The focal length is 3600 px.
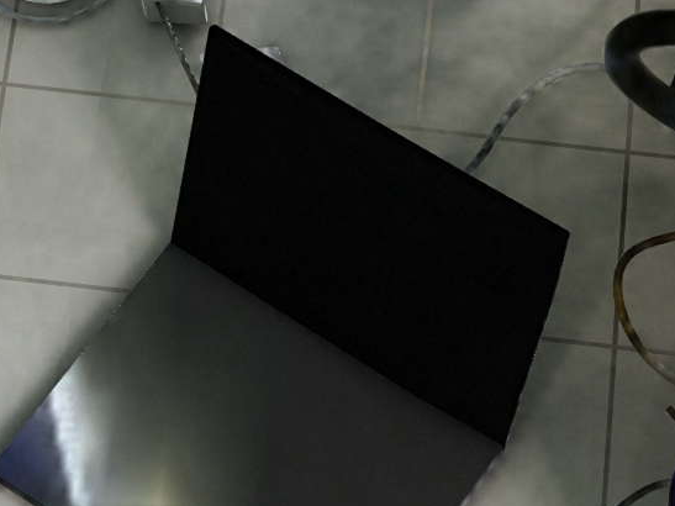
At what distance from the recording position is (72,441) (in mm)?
2498

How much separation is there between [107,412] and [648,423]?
376 mm

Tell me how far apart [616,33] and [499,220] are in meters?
0.16

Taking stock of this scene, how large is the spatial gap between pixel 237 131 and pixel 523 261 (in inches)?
8.93

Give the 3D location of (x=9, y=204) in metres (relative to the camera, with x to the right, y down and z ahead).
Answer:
(-0.236, -0.035, 2.598)

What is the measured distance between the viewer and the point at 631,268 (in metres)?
2.56

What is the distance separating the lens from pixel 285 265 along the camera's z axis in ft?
8.22

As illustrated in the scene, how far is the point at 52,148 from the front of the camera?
103.03 inches

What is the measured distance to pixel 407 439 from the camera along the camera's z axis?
2.49m

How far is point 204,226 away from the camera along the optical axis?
99.66 inches

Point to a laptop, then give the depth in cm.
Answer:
(339, 304), 249.5 cm

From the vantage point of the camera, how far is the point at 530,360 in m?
2.42

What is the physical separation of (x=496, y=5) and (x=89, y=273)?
364mm

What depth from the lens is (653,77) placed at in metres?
2.47

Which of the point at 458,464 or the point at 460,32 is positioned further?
the point at 460,32

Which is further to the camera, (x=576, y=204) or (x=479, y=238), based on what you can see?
(x=576, y=204)

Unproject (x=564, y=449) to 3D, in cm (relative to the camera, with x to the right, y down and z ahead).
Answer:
(15.7, 13.6, 249.6)
